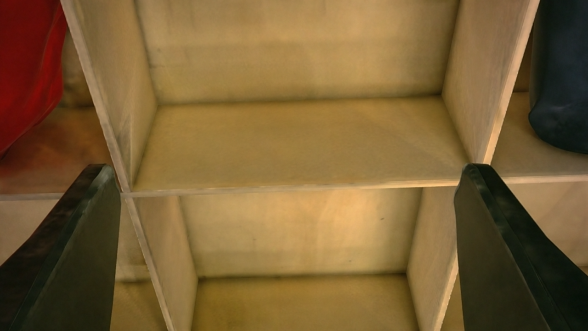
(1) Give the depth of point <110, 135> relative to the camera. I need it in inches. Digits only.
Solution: 6.0
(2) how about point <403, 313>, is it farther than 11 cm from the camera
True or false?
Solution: true
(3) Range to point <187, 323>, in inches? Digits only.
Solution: 9.7
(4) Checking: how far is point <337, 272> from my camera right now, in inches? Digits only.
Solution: 10.8
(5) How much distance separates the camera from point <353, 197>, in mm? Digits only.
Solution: 238
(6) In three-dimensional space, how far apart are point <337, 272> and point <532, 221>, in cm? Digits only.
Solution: 17.9
